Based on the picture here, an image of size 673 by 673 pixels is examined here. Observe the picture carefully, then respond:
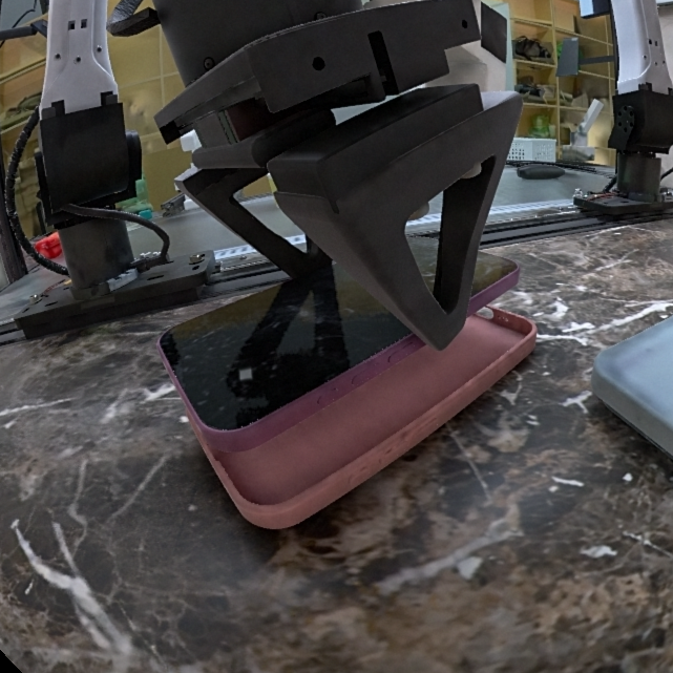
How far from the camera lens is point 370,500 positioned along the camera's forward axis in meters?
0.109

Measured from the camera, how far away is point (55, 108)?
17.8cm

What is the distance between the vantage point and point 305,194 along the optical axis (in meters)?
0.061

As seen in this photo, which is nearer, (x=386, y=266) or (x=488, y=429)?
(x=386, y=266)

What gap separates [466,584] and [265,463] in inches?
2.89

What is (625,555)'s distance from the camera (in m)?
0.068

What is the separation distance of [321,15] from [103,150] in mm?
231

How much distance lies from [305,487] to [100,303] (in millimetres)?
246

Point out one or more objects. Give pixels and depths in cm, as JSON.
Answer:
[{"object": "black phone", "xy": [257, 371], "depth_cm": 11.0}]

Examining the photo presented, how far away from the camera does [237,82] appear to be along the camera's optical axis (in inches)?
2.15

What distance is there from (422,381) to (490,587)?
8.9 cm

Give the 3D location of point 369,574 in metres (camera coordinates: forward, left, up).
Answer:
(0.087, -0.006, -0.064)

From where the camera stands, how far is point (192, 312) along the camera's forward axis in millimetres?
257

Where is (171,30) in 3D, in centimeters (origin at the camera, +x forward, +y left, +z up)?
(6.7, 4.7, 7.3)

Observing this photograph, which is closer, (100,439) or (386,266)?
(386,266)

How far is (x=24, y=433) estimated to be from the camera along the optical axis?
0.497 ft

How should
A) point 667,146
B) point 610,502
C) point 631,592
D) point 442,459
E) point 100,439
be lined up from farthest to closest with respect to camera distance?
point 667,146 > point 100,439 > point 442,459 > point 610,502 > point 631,592

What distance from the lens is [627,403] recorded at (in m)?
0.095
